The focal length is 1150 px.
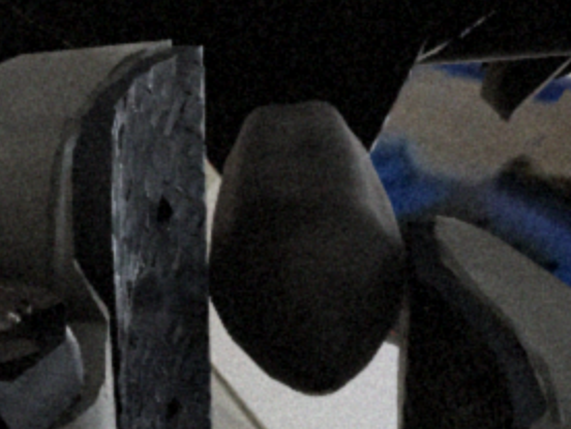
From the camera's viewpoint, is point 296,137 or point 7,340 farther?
point 296,137

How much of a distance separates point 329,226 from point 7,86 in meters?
0.035

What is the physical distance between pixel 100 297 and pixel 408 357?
3.7 centimetres

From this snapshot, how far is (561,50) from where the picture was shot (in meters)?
0.147

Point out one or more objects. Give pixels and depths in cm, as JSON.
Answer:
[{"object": "black elongated pod", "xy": [313, 241], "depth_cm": 10.0}]

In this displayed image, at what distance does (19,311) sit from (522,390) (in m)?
0.038

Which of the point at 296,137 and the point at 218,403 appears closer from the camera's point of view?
the point at 296,137

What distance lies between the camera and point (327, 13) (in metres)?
0.134

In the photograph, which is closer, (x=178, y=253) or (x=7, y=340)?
(x=7, y=340)

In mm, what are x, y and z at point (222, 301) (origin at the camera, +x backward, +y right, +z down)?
(-105, -6, 8)

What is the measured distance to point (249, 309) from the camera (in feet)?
0.327

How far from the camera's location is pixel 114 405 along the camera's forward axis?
75 mm

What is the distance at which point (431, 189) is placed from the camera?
310mm

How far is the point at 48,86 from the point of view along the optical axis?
78 millimetres

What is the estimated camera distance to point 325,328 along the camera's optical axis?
0.095m

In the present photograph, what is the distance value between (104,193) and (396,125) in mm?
261

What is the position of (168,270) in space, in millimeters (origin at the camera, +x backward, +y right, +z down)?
(-90, -9, 4)

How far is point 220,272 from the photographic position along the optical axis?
0.105m
